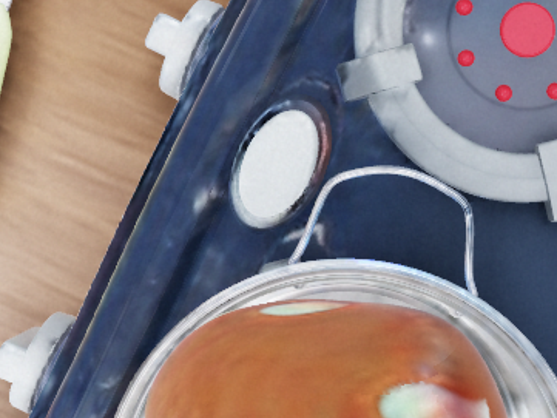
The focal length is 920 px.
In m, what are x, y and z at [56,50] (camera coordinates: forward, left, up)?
(0.268, 0.063, 0.046)

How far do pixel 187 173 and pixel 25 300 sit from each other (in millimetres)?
79

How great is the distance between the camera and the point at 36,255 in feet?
0.89

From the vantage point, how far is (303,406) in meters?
0.12

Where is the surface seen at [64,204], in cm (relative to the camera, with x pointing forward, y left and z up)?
(26.9, 6.1, 0.1)

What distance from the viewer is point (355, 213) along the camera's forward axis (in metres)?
0.22

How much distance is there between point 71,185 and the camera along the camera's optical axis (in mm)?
269

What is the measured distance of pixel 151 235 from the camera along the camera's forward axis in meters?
0.22

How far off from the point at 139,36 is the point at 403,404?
17.7 centimetres

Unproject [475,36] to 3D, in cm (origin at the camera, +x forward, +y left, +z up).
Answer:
(21.3, -4.6, 4.1)

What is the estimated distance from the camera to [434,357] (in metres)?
0.12

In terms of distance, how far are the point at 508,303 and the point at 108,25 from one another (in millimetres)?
136

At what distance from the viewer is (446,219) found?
0.22 meters

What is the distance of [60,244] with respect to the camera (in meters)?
0.27

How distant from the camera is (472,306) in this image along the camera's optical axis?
18.2 cm
